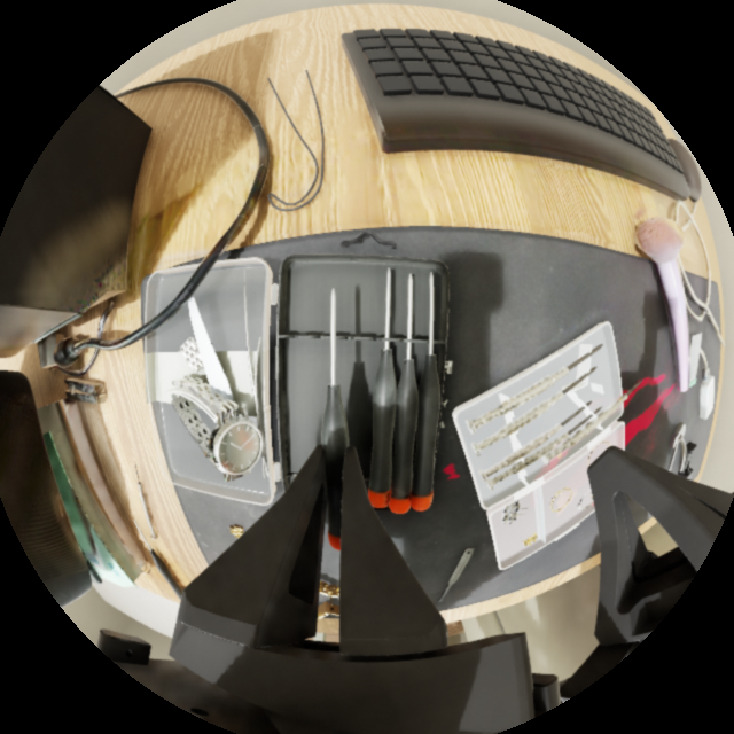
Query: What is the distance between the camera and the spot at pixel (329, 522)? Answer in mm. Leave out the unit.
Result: 101
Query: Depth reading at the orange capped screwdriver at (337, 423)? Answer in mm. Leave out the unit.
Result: 96
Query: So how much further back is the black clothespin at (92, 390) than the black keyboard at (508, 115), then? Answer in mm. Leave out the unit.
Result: 26
